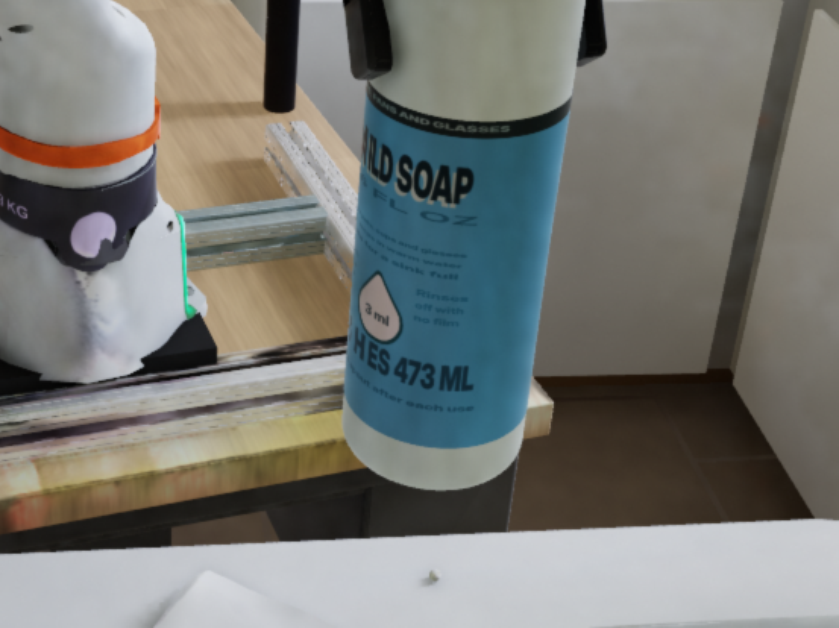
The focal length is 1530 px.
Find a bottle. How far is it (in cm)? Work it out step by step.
Location: (421, 328)
Edges: (358, 195), (553, 214)
Size in the image = sqrt((553 - 358)^2 + (214 - 195)^2) = 196 px
Real size ≈ 5.9 cm
Depth = focal length * real size / size in the image = 1530 * 5.9 / 196 = 46.1 cm
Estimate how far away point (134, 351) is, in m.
1.029
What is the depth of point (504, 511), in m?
1.150
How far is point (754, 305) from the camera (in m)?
2.222
